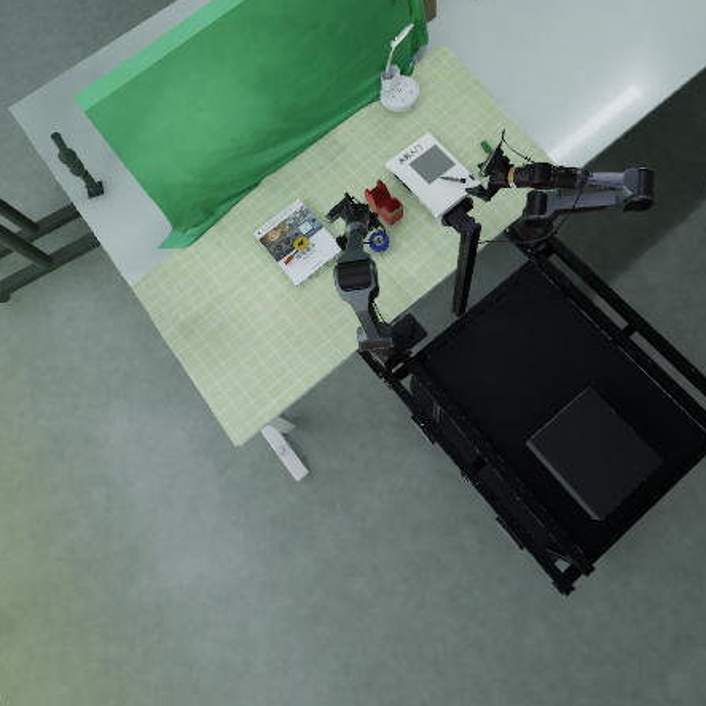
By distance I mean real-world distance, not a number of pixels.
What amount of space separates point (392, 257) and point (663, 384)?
0.863m

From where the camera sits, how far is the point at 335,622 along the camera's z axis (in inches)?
87.70

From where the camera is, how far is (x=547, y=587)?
2158mm

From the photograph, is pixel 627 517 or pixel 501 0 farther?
pixel 501 0

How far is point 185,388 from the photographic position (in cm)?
252.7

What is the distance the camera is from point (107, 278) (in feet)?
8.890

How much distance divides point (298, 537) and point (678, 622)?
141.3cm

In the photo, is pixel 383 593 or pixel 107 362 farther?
pixel 107 362

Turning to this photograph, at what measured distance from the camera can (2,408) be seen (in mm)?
2612

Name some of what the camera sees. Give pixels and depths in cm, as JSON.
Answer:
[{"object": "white table lamp", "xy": [392, 91], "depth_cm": 186.7}, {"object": "book", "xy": [294, 217], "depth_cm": 180.7}]

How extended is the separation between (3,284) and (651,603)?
9.786 ft

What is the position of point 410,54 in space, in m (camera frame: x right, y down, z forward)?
(0.197, -1.026, 1.867)

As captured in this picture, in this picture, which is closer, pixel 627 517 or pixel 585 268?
pixel 627 517

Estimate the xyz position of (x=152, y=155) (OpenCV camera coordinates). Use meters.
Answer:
(-0.540, -0.534, 1.518)

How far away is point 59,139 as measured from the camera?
1690 millimetres

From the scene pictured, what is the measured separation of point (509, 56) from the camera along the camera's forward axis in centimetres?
188.3

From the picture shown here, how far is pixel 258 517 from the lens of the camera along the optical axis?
2.356 meters

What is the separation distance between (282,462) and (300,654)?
0.686m
